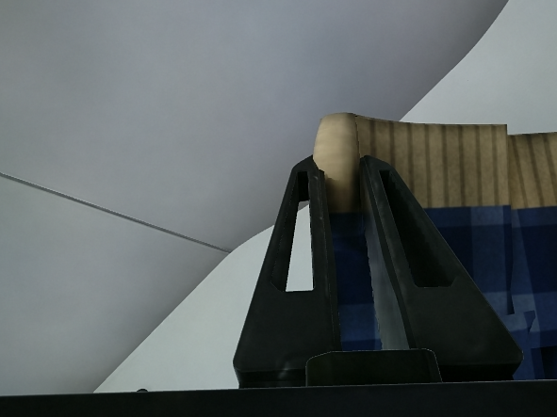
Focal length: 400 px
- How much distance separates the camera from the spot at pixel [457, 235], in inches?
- Estimated at 5.8in.
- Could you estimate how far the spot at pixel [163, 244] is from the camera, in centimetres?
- I'd say 46.0cm.
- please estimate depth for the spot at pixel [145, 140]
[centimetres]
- It's roughly 36.0cm from the lens.
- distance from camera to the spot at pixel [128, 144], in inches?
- About 14.1in.
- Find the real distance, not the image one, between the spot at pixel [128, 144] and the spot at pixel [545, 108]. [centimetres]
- Roughly 32.2cm in a straight line.
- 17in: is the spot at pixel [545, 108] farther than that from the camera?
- no
